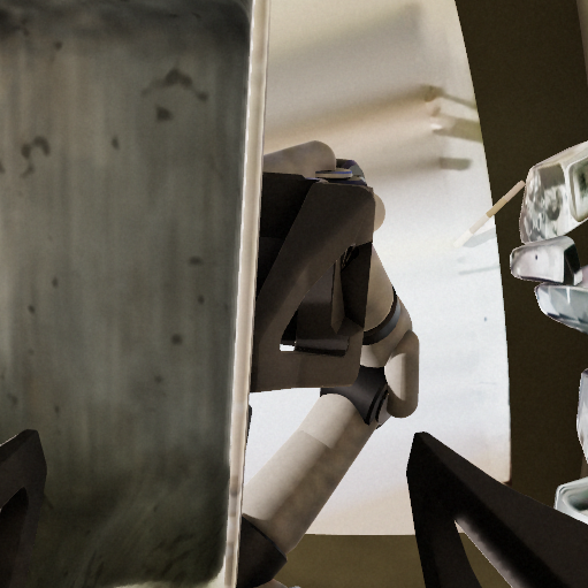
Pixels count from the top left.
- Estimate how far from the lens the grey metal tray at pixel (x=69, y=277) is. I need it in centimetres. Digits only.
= 15.9
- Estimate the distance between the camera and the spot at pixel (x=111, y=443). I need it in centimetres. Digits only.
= 17.2
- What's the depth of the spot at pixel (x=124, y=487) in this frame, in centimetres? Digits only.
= 17.3
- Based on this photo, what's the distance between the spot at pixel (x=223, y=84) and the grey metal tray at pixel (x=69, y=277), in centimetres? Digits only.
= 7.0
